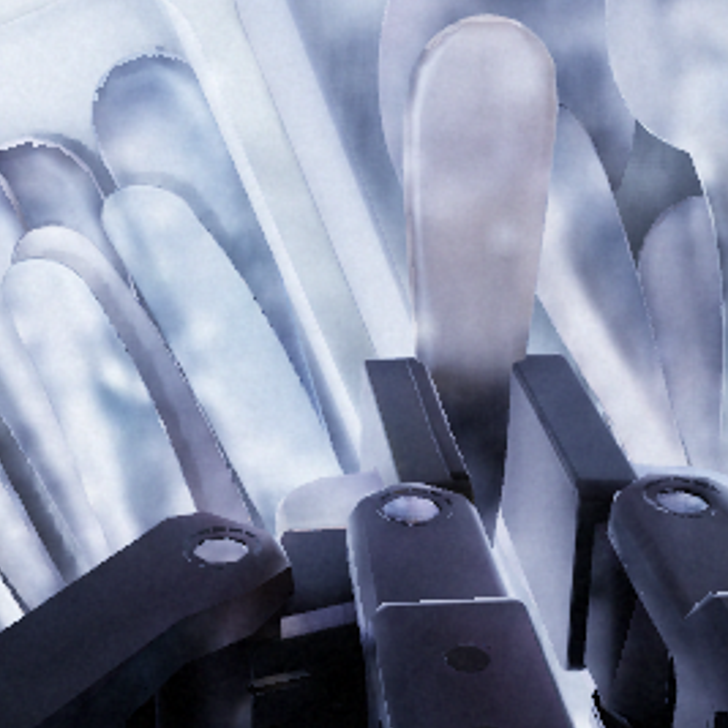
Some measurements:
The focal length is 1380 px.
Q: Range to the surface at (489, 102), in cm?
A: 15.2 cm
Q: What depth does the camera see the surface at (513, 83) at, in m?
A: 0.152 m
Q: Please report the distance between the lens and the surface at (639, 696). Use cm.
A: 12.9 cm
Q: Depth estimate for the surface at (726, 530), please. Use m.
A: 0.122 m
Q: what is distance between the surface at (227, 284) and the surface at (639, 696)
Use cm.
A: 10.3 cm
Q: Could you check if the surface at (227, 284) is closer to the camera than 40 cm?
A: yes
